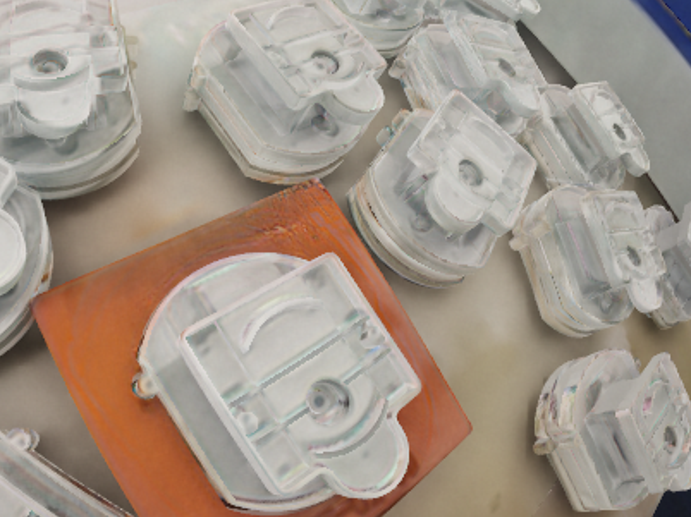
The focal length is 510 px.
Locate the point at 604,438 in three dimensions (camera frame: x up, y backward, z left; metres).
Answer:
(-0.076, -0.185, -0.107)

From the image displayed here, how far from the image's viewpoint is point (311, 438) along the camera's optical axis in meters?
0.109

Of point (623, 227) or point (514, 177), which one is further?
point (623, 227)

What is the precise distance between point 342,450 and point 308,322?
31 mm

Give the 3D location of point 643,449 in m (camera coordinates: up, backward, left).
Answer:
(-0.073, -0.161, -0.113)

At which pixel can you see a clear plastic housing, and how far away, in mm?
(590,289), 211 mm

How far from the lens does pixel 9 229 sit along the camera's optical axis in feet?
0.330

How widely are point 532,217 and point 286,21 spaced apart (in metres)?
0.139

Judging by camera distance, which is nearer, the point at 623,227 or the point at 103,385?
the point at 103,385

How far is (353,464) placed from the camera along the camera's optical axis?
0.111 metres

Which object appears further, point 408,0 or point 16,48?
point 408,0

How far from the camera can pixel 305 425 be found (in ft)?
0.361

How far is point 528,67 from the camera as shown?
0.222 m

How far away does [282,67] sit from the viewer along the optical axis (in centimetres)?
15.3

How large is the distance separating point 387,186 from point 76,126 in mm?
111

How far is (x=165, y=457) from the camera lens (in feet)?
0.382

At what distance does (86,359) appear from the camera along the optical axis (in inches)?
4.57

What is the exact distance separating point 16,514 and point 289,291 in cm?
8.2
